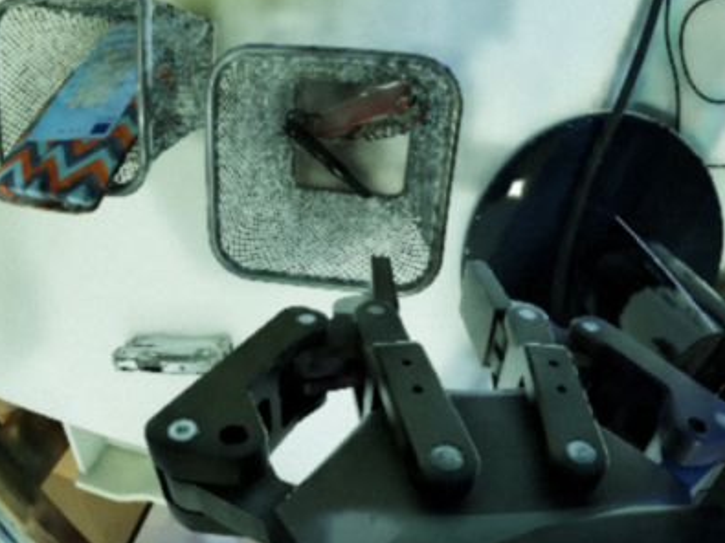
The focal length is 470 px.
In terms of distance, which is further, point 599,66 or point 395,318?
point 599,66

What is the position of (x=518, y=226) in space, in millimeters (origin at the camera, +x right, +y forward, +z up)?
(94, 272, 27)

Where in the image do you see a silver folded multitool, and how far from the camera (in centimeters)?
[184, 349], 32.0 centimeters

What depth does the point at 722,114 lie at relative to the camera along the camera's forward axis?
0.793 ft

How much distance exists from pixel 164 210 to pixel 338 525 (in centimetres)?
28.7

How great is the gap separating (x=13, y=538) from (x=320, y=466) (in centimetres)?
72.4

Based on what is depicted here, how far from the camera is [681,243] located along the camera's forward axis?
0.863 feet

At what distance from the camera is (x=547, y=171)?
25.7cm

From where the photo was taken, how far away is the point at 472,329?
0.156 meters

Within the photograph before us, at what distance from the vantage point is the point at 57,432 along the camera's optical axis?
0.626m

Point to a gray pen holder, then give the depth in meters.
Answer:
[320, 85], 0.262 meters

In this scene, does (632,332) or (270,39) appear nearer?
(632,332)

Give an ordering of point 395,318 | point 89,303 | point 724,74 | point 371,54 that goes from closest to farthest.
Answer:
1. point 395,318
2. point 371,54
3. point 724,74
4. point 89,303

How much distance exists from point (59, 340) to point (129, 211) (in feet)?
0.533

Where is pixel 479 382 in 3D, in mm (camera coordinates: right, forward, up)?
(89, 341, -83)

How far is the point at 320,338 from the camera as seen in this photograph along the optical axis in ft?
0.381

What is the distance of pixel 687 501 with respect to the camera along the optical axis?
0.221 ft

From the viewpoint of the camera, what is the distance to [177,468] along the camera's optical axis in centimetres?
7.6

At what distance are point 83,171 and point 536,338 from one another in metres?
0.186
